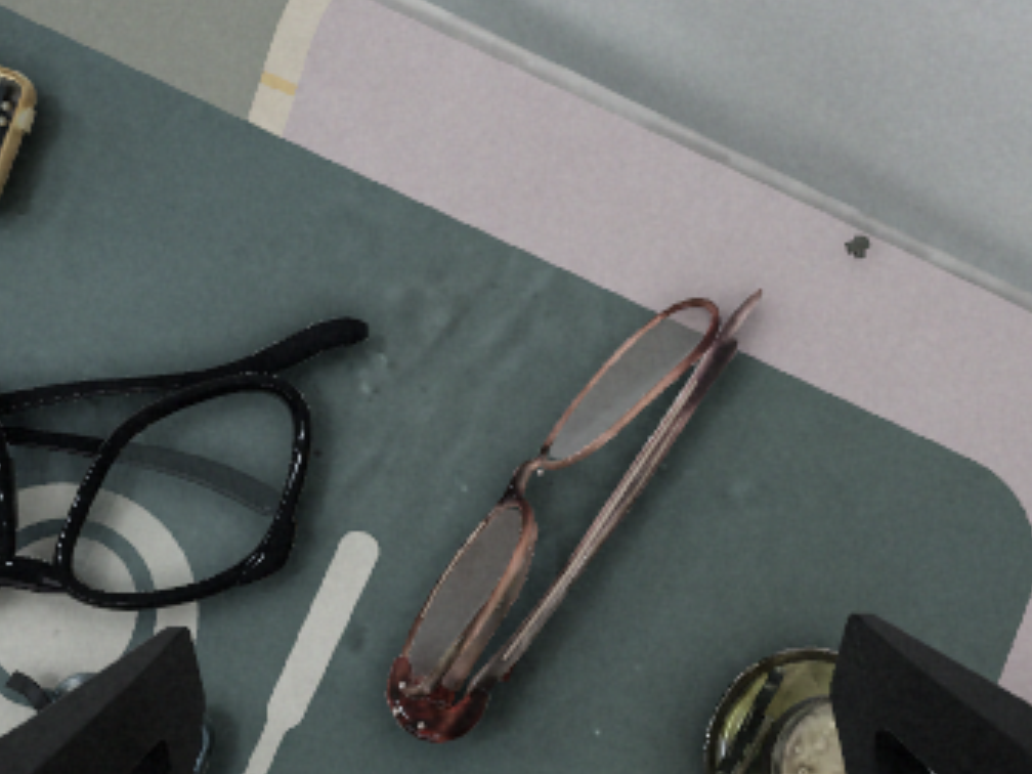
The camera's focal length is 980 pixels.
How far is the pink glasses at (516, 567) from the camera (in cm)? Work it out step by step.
Real size ~ 14.9 cm
Endpoints: (403, 727), (708, 298)
Size in the image = sqrt((708 - 403)**2 + (727 - 298)**2) = 526 px
Depth = focal length * real size / size in the image = 980 * 14.9 / 526 = 27.8 cm
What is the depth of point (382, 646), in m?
0.278
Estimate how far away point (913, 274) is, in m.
0.303
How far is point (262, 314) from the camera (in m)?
0.283
